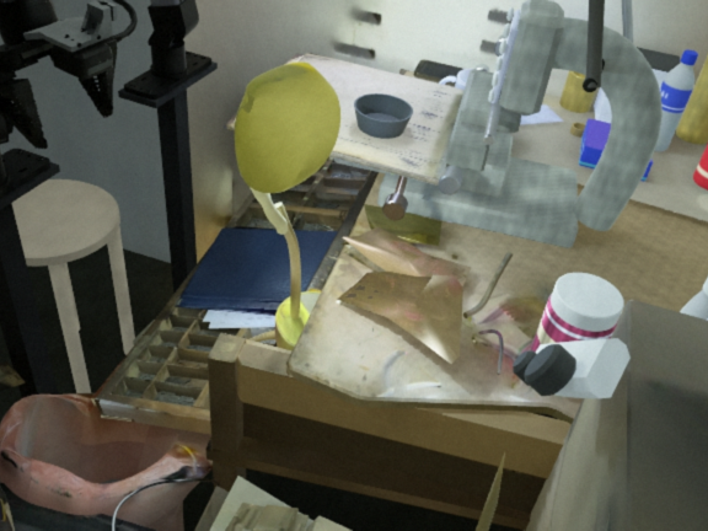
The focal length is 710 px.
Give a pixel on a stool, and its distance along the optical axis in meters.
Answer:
(51,208), 1.587 meters

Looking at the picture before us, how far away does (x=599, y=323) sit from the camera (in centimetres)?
77.4

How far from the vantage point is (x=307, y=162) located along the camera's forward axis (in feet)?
2.265

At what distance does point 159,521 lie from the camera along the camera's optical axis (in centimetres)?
103.9

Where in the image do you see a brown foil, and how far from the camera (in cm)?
(439, 300), 89.9 cm

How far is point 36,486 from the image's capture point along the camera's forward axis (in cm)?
96.5

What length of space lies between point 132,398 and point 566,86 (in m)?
1.022

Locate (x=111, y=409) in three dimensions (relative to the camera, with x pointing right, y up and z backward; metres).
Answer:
(-0.368, -0.219, -1.089)

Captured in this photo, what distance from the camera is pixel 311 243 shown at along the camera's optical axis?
4.445 ft

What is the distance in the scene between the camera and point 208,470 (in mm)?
1031

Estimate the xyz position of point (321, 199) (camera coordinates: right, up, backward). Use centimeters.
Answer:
(-7.0, 14.1, -152.5)

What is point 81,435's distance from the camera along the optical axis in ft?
3.664

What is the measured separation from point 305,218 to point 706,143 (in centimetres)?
82.4

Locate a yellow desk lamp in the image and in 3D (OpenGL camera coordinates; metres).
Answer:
[293,129], at (-0.061, 0.136, -0.712)

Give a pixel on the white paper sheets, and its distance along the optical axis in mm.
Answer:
(256,321), 1196 mm

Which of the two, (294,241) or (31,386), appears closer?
(294,241)

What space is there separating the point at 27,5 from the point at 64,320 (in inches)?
40.22

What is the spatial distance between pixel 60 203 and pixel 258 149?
1048 millimetres

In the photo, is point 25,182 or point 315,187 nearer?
point 25,182

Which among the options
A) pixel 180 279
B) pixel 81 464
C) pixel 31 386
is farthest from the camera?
pixel 180 279

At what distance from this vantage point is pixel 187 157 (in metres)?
1.498
